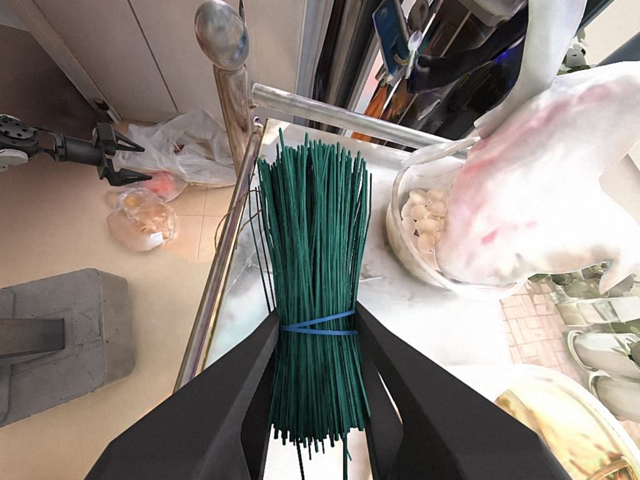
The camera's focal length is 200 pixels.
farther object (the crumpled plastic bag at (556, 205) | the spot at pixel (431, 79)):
The spot at pixel (431, 79)
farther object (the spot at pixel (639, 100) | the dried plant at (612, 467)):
The dried plant at (612, 467)
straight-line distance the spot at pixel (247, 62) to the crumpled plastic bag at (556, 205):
158 centimeters
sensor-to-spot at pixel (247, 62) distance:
119 centimeters
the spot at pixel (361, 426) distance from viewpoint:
7 centimeters
